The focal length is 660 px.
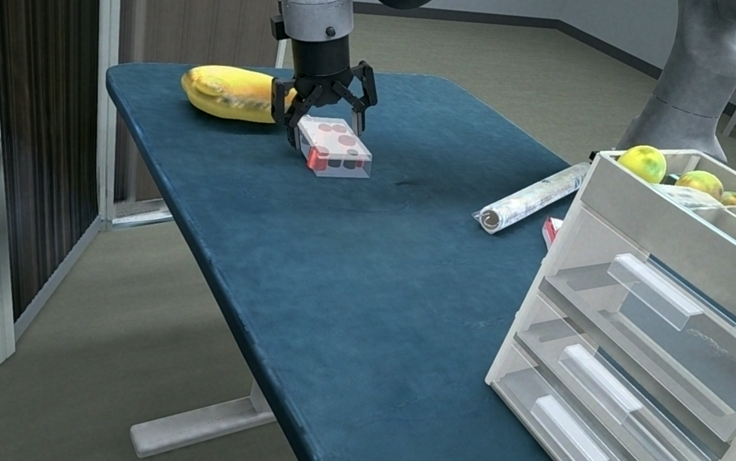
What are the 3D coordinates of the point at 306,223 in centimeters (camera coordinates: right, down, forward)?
(-7.4, -0.8, 80.2)

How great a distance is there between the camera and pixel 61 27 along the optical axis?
1375 mm

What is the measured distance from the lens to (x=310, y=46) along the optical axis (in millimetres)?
833

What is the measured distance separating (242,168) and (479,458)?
49.7cm

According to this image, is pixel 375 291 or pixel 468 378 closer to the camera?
pixel 468 378

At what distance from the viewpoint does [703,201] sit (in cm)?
49.7

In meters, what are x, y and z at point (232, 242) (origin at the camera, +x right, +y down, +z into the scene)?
(-0.150, 0.014, 0.732)

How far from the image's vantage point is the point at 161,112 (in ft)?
3.17

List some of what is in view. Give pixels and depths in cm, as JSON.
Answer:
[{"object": "white long roll", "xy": [547, 193], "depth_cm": 96.4}, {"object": "yellow lemon-like toy", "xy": [648, 160], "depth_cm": 50.1}]

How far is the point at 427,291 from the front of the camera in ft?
2.44

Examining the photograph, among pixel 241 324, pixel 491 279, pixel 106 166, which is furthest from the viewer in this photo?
pixel 106 166

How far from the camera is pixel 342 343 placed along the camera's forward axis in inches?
25.03

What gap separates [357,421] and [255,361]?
11.1 centimetres

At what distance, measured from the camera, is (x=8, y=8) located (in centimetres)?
114.4

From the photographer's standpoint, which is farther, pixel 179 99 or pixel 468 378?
pixel 179 99

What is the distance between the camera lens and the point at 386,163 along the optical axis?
1.00m

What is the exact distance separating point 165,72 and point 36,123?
43.8 cm

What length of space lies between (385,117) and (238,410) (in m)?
0.73
